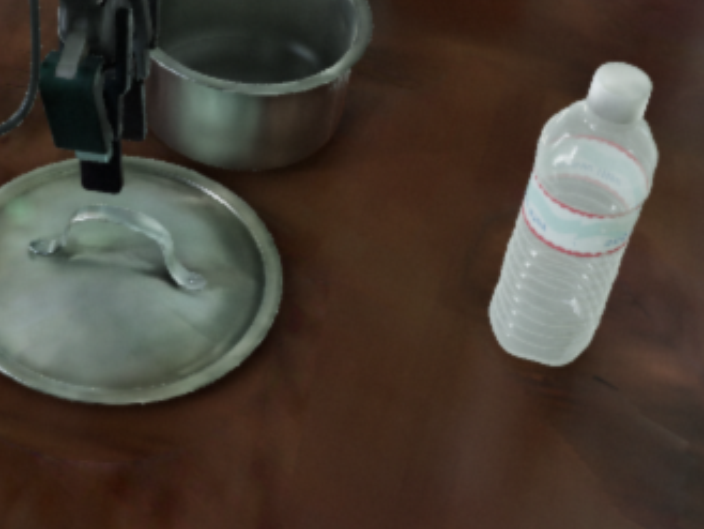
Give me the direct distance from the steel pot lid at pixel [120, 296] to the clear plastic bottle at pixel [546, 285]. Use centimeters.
24.2 cm.
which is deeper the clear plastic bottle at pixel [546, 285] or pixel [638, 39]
Pixel [638, 39].
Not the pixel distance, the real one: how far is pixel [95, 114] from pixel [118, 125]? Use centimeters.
4.4 cm.
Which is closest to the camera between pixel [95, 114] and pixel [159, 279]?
Pixel [95, 114].
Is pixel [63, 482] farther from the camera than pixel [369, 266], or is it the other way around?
Pixel [369, 266].
